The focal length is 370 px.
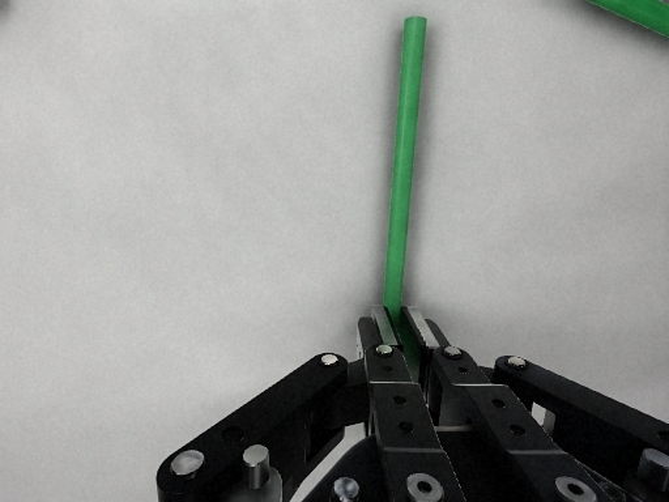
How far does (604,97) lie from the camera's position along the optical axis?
0.484 feet

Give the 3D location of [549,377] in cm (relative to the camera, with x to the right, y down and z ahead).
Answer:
(6.2, 3.7, 10.9)

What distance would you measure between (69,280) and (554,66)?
21.7 centimetres

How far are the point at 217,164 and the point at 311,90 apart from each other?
0.155 ft

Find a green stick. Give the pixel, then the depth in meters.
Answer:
(399,243), 0.152 meters

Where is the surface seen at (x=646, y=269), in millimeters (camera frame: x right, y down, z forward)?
(139, 8, 167)

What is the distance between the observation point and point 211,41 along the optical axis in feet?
0.457

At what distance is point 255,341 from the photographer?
171 millimetres

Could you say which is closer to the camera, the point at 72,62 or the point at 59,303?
the point at 72,62

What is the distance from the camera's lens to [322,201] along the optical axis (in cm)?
15.6

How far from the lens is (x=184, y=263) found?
16.1 cm

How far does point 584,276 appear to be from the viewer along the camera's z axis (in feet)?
0.547

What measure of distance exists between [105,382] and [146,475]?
5.5 cm

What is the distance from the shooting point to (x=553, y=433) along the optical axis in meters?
0.102

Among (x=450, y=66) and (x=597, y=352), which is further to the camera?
(x=597, y=352)

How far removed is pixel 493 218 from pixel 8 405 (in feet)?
0.785

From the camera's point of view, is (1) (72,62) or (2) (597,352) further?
(2) (597,352)

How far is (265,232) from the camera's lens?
0.158 metres
